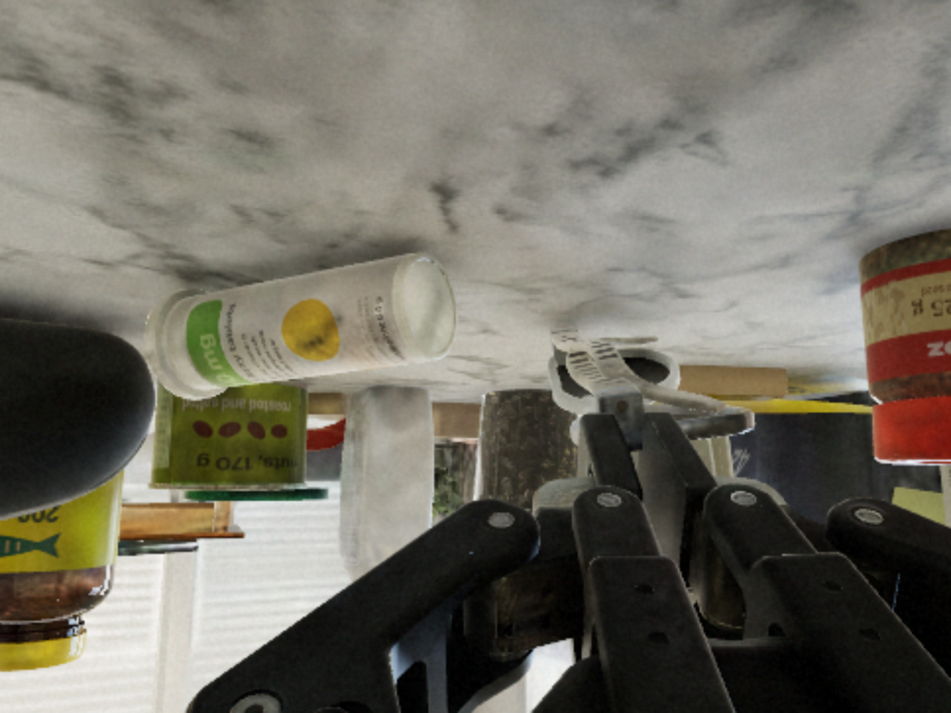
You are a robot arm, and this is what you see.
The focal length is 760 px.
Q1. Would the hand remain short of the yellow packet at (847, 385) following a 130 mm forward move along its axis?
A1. Yes.

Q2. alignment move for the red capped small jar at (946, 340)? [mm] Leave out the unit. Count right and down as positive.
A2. [74, -23]

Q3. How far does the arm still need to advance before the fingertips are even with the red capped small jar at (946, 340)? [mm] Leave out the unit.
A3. 8

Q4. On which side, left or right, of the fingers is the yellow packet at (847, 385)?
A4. right

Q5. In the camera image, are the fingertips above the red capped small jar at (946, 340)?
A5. No.

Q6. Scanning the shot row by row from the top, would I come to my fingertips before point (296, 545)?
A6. Yes.

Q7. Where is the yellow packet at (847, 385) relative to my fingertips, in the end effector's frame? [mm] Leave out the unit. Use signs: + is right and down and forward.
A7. [183, 82, 254]

